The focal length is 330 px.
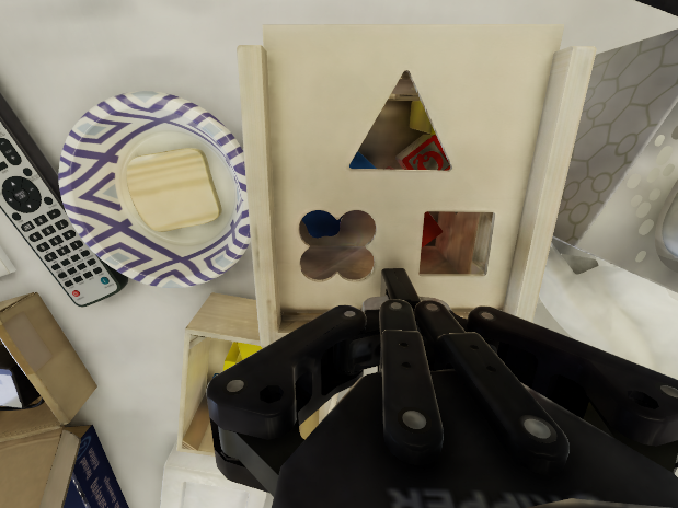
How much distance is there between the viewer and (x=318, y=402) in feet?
0.363

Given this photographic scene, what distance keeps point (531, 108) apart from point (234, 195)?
0.220m

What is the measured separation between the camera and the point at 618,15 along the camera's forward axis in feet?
0.795

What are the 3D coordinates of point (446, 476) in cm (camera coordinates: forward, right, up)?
(6.7, 2.1, -4.4)

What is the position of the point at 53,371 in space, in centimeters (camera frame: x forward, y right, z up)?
(30.8, -26.9, -11.0)

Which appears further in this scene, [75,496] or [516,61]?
[75,496]

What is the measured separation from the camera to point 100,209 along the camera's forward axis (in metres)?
0.263

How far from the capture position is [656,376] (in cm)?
9.1

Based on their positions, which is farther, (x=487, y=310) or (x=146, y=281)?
(x=146, y=281)

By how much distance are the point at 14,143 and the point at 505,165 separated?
34.2 centimetres

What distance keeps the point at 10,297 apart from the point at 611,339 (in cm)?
53.3

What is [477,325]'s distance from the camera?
0.384 feet

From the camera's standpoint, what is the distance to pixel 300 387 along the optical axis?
11.0 centimetres

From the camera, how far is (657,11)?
0.242 meters

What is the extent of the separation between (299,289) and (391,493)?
0.383 ft

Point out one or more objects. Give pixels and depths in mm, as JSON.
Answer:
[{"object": "wooden toy toast slice", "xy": [162, 188], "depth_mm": 269}, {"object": "remote control", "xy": [14, 189], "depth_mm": 256}]

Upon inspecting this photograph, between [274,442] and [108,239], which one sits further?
[108,239]

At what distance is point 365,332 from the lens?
0.388ft
